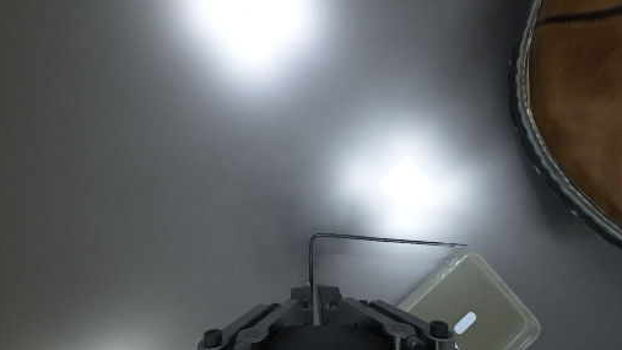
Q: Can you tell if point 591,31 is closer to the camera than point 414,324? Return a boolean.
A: false
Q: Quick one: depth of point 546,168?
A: 230mm
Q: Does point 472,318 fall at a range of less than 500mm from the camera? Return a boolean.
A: true
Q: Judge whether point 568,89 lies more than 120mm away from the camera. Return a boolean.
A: true
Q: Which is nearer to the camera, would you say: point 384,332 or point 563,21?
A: point 384,332
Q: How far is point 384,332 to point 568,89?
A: 201mm
